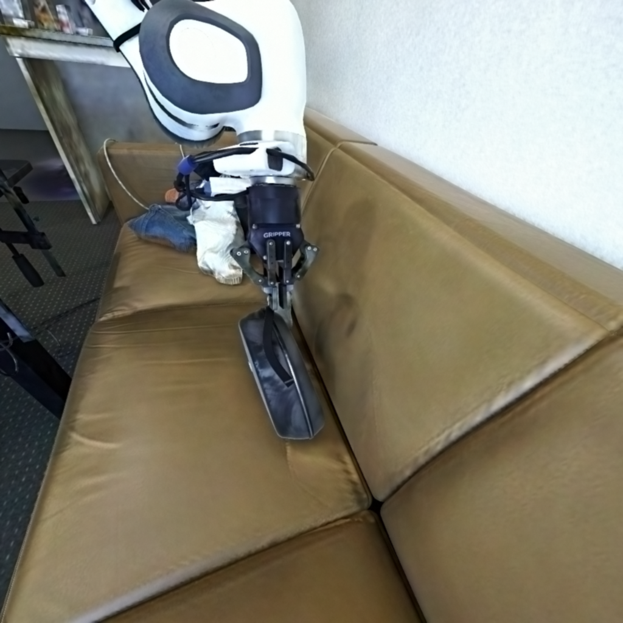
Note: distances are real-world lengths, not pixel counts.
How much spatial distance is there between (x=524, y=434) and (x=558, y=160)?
0.337 metres

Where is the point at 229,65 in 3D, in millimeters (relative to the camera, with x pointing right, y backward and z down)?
(-79, -262, -238)

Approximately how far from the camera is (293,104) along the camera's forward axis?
312mm

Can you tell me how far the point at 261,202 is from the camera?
343mm

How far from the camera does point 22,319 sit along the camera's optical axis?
124.0 centimetres

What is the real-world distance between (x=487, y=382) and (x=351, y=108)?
2.608ft

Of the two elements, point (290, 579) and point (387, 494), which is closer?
point (290, 579)

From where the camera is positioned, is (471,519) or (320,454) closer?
(471,519)

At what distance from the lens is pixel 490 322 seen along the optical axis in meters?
0.294

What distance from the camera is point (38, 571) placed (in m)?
0.359

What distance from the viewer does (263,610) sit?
0.359 meters

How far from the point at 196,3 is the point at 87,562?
2.181ft

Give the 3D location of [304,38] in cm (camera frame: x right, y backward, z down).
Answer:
(-2.5, -95.4, -96.4)

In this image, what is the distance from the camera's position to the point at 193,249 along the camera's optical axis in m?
0.918

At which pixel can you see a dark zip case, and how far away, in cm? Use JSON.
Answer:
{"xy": [268, 332], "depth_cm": 41.2}

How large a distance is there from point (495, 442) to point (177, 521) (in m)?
0.450

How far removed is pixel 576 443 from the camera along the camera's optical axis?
220mm

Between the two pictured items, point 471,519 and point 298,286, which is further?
point 298,286
